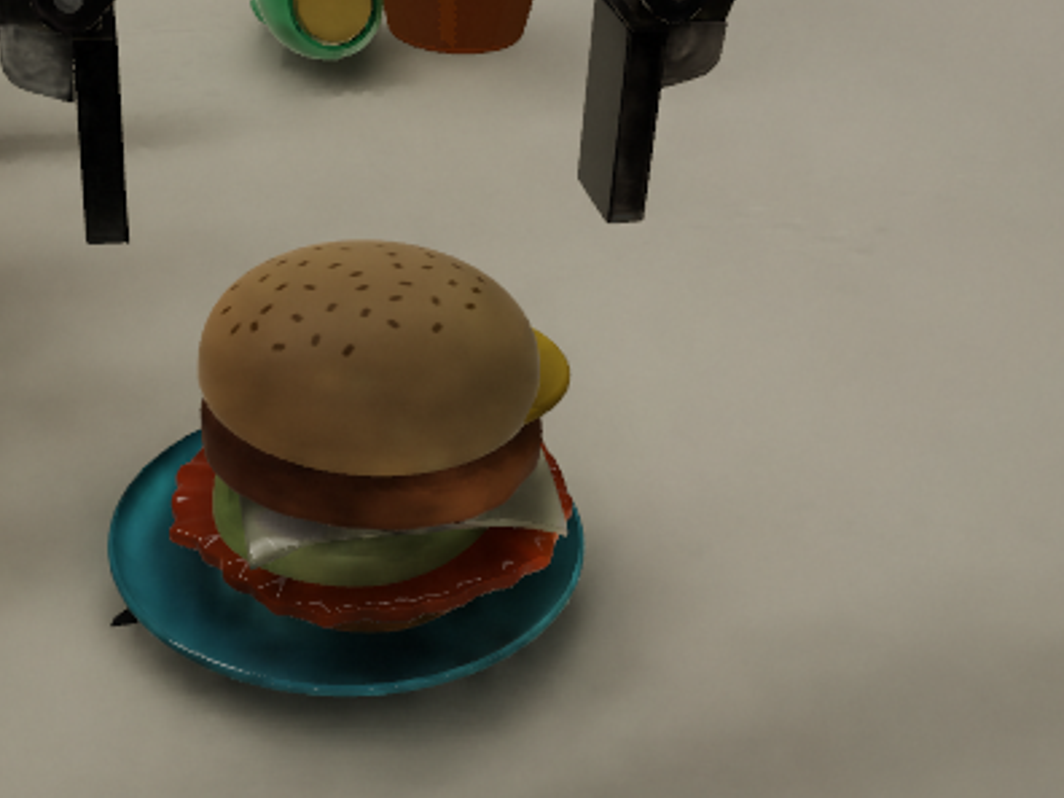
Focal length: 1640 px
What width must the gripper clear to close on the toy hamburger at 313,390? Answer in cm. 6.3 centimeters.
